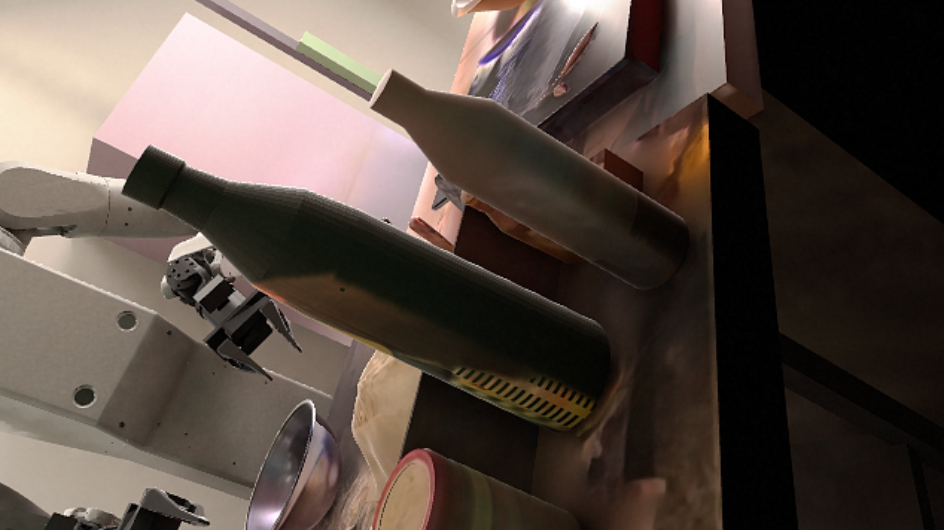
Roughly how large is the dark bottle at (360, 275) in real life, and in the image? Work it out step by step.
Real span ≈ 30.7 cm
Opposite edges: (171, 186), (604, 391)
Span in the image = √((604 - 171)² + (391 - 186)²) = 479 px
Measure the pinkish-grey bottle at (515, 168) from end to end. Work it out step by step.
Real span ≈ 23.6 cm
Opposite edges: (378, 83), (678, 270)
Span in the image = √((678 - 378)² + (270 - 83)²) = 354 px
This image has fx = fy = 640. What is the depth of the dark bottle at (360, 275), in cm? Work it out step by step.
Distance from the camera = focal length · real span / span in the image = 640 · 30.7 / 479 = 41.0 cm
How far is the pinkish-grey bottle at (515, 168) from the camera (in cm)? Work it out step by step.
Distance from the camera = focal length · real span / span in the image = 640 · 23.6 / 354 = 42.7 cm
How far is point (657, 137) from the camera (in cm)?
53.9
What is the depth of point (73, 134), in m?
2.284
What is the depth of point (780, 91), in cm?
58.2
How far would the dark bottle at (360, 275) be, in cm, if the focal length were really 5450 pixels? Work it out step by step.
Distance from the camera = focal length · real span / span in the image = 5450 · 30.7 / 479 = 349.3 cm
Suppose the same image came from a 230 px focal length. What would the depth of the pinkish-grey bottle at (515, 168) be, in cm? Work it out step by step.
Distance from the camera = focal length · real span / span in the image = 230 · 23.6 / 354 = 15.3 cm
